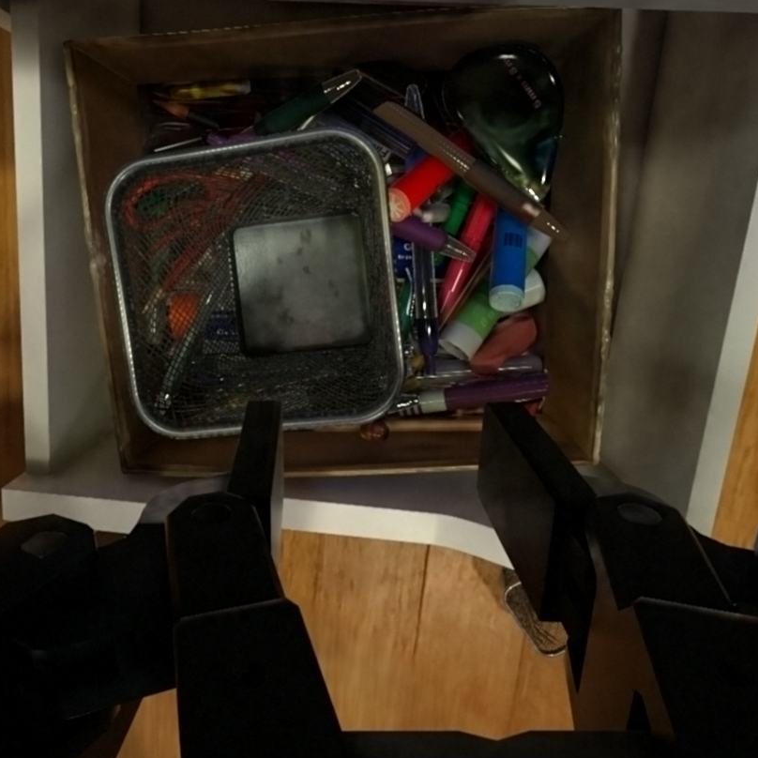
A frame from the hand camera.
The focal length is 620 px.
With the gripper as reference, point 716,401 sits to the right.
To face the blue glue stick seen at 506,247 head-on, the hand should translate seventy-nine millimetres to the right and eleven millimetres up.
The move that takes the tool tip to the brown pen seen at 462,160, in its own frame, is fifty-seven millimetres to the right, fifty millimetres up and one hundred ninety-three millimetres forward.
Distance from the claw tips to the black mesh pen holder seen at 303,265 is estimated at two hundred millimetres.
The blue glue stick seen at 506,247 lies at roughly two hundred ninety-five millimetres from the camera.
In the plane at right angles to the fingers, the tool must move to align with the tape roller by eighty millimetres to the right and sixty-two millimetres up.
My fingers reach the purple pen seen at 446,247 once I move fifty-two millimetres to the right, nine millimetres up and one hundred ninety-two millimetres forward.
